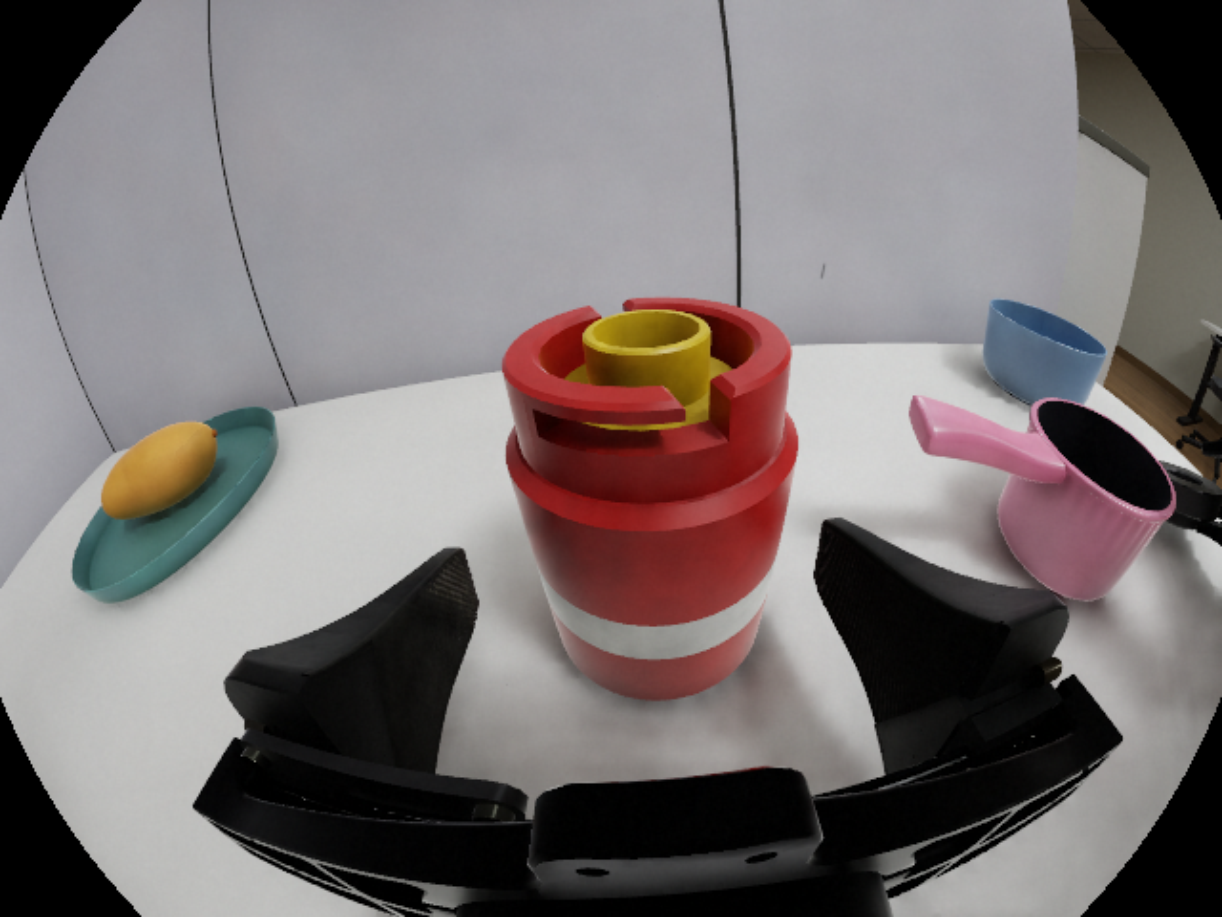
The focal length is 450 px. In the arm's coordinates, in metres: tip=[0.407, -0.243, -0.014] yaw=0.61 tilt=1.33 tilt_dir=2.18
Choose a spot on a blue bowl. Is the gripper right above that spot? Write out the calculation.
Blue bowl: at (1035, 346)
Spot straight below the gripper: (647, 595)
Gap right in the picture ~ 0.287 m
Gap up in the picture ~ 0.131 m
Picture right, in the arm's axes = (cos(yaw), sin(yaw)) = (cos(0.61), sin(0.61)) = (0.820, 0.573)
Picture up, in the arm's axes = (-sin(yaw), cos(yaw)) = (-0.573, 0.820)
Move = gap right * picture right + gap up * picture up = 0.287 * (0.820, 0.573) + 0.131 * (-0.573, 0.820) = (0.160, 0.272) m
Target = tip + move = (0.407, -0.243) + (0.160, 0.272) = (0.567, 0.029) m
Length of the move = sqrt(0.160**2 + 0.272**2) = 0.316 m
Lined up (within 0.02 m)? 0.316 >= 0.02, so no
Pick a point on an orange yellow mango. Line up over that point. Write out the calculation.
Orange yellow mango: at (172, 470)
Spot straight below the gripper: (647, 595)
Gap right in the picture ~ -0.316 m
Gap up in the picture ~ 0.084 m
Picture right, in the arm's axes = (cos(yaw), sin(yaw)) = (cos(0.61), sin(0.61)) = (0.820, 0.573)
Picture up, in the arm's axes = (-sin(yaw), cos(yaw)) = (-0.573, 0.820)
Move = gap right * picture right + gap up * picture up = -0.316 * (0.820, 0.573) + 0.084 * (-0.573, 0.820) = (-0.307, -0.112) m
Target = tip + move = (0.407, -0.243) + (-0.307, -0.112) = (0.100, -0.355) m
Length of the move = sqrt((-0.307)**2 + (-0.112)**2) = 0.327 m
Already lined up (within 0.02 m)? 0.327 >= 0.02, so no
